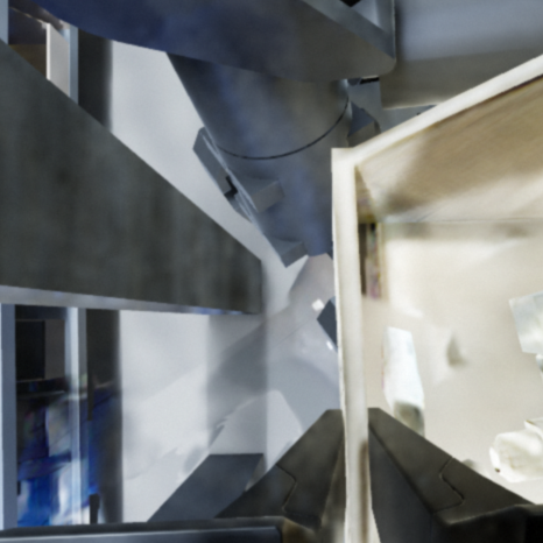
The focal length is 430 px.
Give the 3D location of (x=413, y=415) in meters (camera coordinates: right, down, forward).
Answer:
(0.050, 0.050, 0.134)

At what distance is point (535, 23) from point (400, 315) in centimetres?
9.0

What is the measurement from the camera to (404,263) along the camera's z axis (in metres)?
0.147

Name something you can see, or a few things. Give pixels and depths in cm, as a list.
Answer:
- white elongated block [397, 392]: 13.7 cm

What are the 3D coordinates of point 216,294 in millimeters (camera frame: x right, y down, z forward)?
(-71, 46, 705)

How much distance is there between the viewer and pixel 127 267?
41.8 cm

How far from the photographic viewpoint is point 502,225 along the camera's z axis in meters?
0.143

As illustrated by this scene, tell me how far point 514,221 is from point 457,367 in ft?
0.183

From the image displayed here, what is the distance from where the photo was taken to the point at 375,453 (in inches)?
3.20

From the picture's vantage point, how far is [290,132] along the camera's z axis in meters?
0.151

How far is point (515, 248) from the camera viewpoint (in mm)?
141

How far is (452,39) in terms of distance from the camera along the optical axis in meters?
0.114

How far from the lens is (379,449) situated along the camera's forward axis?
78 millimetres

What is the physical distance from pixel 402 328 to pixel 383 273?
2.0cm
